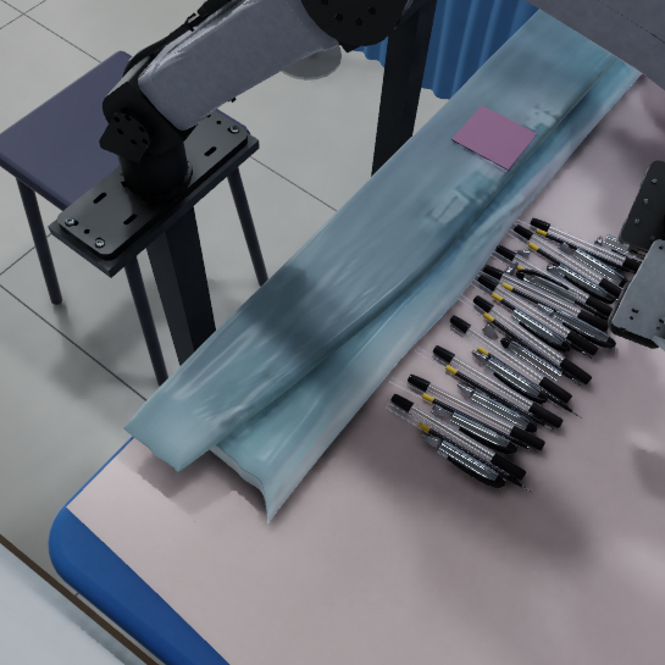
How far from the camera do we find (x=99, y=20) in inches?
77.92

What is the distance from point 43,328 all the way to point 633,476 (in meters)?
1.222

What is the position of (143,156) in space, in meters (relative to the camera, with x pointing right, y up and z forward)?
(-0.164, 0.152, 0.651)

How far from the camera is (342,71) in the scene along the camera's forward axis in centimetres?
192.1

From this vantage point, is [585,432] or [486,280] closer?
[585,432]

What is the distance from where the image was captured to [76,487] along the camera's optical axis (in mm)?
1349

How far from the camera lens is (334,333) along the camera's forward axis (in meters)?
0.626

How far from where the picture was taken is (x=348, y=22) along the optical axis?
430 mm

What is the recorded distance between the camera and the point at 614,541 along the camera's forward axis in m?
0.591

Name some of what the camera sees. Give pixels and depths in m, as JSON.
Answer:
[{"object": "light blue sheet", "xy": [326, 354], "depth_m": 0.621}, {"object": "pen cap", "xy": [608, 271], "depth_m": 0.707}, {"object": "clear pen barrel", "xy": [496, 314], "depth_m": 0.681}]

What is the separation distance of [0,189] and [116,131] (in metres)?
1.206

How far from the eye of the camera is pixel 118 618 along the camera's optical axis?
21.70 inches

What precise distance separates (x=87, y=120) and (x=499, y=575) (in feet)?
3.147

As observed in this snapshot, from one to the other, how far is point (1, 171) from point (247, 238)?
67.6cm

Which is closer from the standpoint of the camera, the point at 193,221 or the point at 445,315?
the point at 445,315

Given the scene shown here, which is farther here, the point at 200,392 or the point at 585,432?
the point at 585,432

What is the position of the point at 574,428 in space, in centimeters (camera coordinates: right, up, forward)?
(20.5, -8.2, 63.8)

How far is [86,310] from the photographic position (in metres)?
1.533
